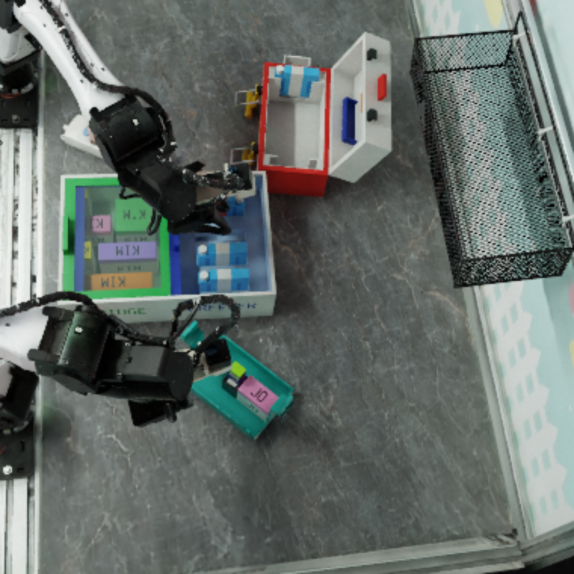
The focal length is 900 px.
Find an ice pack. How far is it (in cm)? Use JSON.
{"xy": [221, 254], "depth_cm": 145.7}
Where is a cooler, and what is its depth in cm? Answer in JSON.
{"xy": [352, 120], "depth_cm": 161.0}
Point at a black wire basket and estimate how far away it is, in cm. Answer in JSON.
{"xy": [434, 148], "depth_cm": 123.8}
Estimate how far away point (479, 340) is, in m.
1.573
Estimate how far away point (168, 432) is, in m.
1.394
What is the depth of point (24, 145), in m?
1.573
